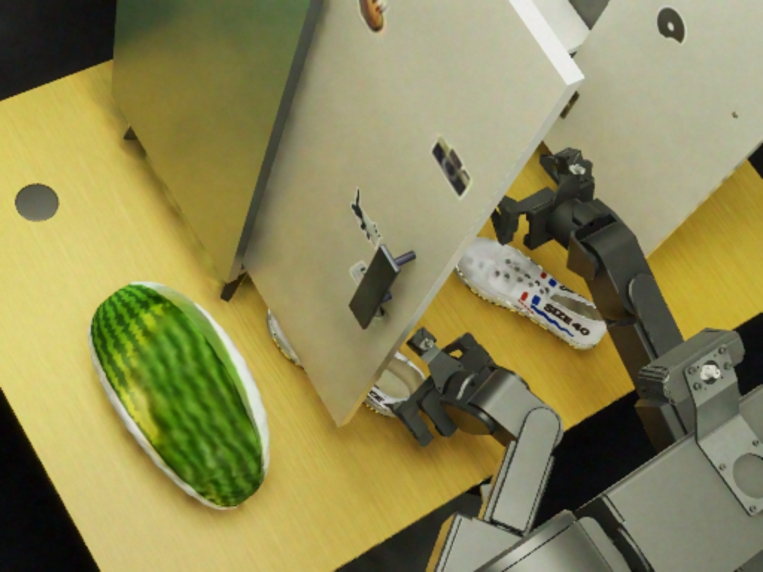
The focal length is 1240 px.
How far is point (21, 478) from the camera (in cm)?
230.4
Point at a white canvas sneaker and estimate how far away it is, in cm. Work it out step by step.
Position in the image: (511, 286)
Edge pixels: (520, 315), (546, 272)
Size in the image = sqrt((546 - 520)^2 + (315 - 272)^2) = 50 px
Actual size ≈ 7.4 cm
Depth = focal length * actual size / size in the image = 1240 * 7.4 / 50 = 183.5 cm
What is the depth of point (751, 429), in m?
1.089
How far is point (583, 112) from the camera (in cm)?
169.8
